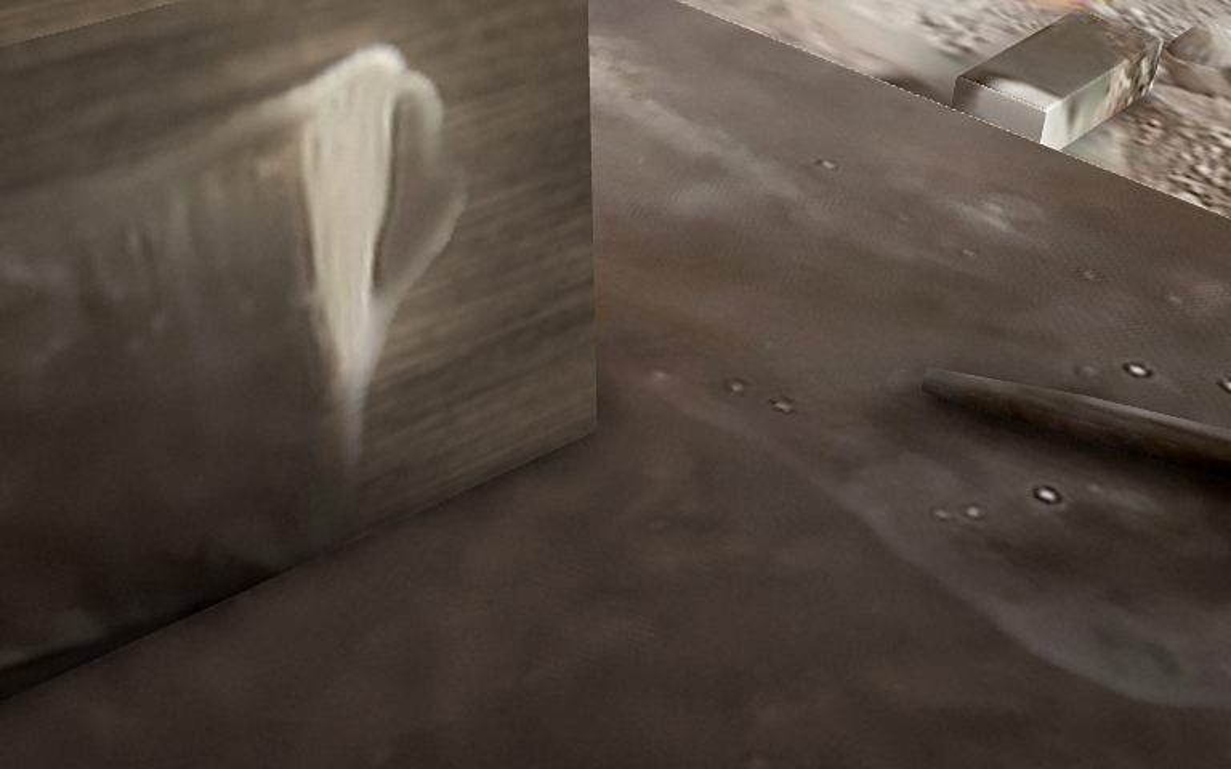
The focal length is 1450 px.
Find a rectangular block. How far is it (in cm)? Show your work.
Pixel: (1105, 72)
Endpoints: (1033, 33), (1088, 131)
Span in the image = sqrt((1088 - 1033)^2 + (131 - 33)^2) = 112 px
Actual span: about 4.7 cm
Depth = focal length * actual span / span in the image = 1450 * 4.7 / 112 = 60.8 cm
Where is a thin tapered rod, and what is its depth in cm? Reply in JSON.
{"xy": [1177, 441], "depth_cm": 35.6}
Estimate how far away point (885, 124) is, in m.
0.502
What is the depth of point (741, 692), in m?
0.308
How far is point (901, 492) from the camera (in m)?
0.356
